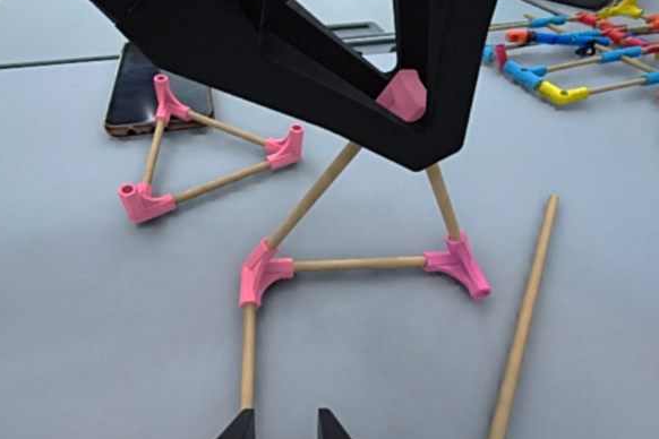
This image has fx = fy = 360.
> I'm aiming for point x=643, y=303: left or right from here?
right
> Please estimate how far point x=79, y=241 lies ahead of the gripper tips along its pointing axis.
approx. 100 millimetres
> How far in front of the tool tip does point x=643, y=303 sit along the tool axis, ignoring sideways offset?
approx. 69 millimetres
> I want to point straight at point x=79, y=241. In my camera view, up or down?
up
> Where is point x=79, y=241 left-right relative to the gripper fingers, and how far?
110 millimetres left
> In the wrist camera, up or down from the end effector centerline, how far is point x=643, y=303?
5 millimetres up
